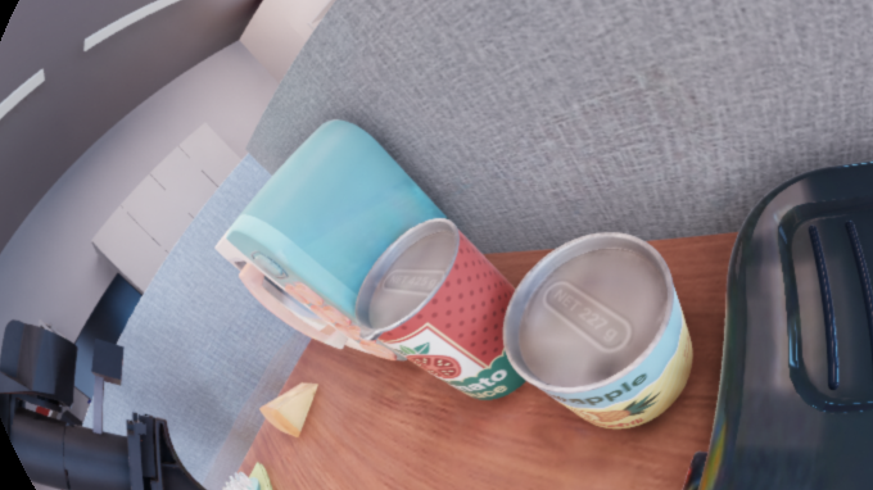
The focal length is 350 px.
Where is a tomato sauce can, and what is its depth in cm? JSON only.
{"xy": [456, 331], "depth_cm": 14.2}
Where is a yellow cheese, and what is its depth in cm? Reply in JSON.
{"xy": [295, 399], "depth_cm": 26.6}
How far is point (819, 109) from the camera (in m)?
0.086
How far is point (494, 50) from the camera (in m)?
0.143
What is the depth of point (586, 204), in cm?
19.6
